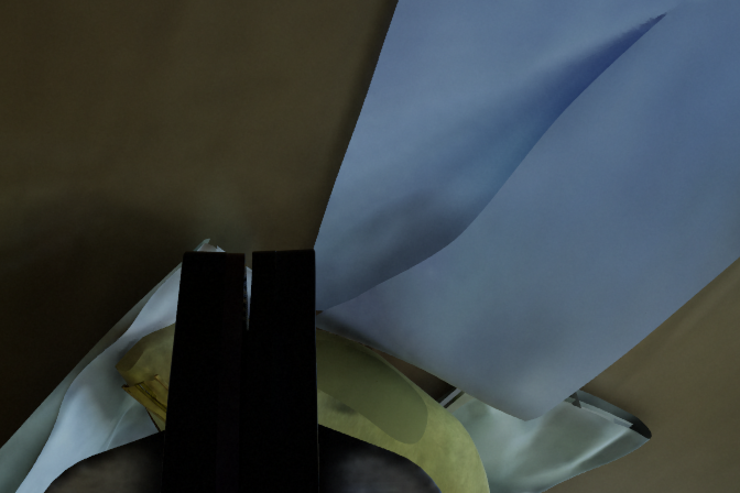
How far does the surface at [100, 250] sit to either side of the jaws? 2 inches left.
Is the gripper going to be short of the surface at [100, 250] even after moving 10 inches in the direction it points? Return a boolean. False
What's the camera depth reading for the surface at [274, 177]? 12 inches.
